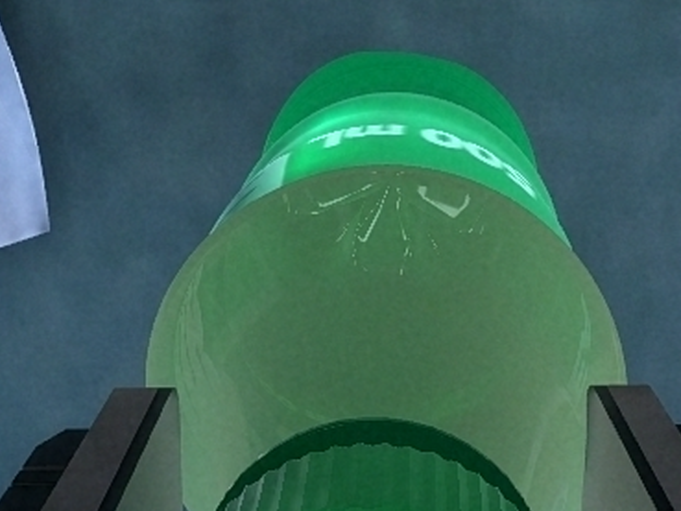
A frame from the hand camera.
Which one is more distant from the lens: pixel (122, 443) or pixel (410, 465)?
Pixel (122, 443).
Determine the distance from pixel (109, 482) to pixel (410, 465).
About 32 mm.
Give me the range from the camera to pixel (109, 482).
About 123 mm.
